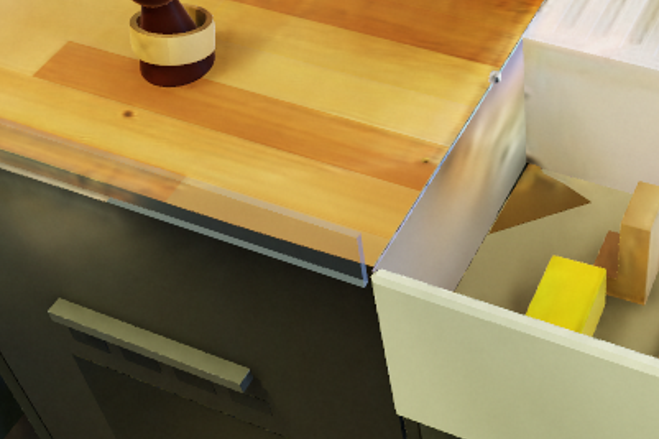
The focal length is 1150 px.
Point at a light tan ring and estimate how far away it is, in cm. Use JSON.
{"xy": [201, 36], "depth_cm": 56.6}
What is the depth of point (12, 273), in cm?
69.3
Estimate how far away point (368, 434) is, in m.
0.638
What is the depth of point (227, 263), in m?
0.572
